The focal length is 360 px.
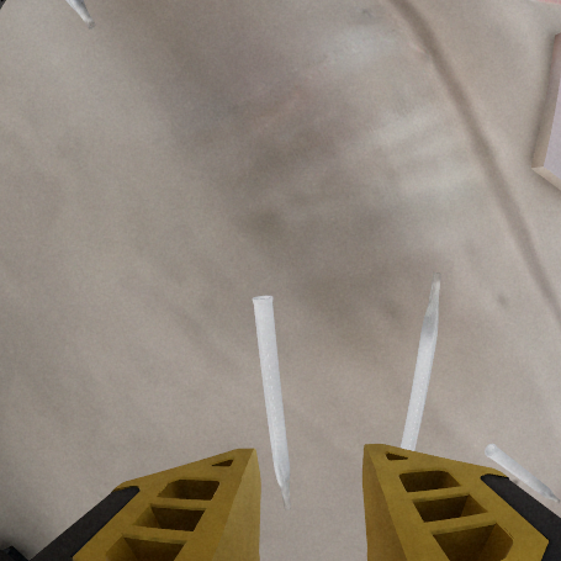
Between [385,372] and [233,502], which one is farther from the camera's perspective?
[385,372]

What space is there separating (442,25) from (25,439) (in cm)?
27.3

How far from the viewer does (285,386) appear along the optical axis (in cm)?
14.0

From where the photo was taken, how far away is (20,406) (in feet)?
0.446

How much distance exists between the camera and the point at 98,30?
4.59 inches

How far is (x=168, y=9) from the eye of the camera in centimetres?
11.7

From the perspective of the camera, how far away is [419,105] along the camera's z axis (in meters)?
0.127

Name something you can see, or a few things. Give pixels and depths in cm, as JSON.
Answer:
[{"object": "tube", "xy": [266, 324], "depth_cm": 12.8}]

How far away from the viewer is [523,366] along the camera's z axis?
5.70 inches

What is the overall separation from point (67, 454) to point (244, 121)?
0.546ft

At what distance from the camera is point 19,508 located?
144mm

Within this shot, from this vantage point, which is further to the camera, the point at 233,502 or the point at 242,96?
the point at 242,96

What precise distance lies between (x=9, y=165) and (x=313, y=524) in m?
0.222

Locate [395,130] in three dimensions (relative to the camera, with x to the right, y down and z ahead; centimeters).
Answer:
(4.3, -6.0, 12.8)

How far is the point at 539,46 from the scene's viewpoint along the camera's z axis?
123 millimetres

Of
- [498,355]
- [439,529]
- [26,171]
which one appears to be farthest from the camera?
[498,355]

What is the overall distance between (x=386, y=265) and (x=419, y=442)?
84mm

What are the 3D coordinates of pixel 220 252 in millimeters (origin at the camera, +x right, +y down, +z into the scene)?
(-22, -11, 132)
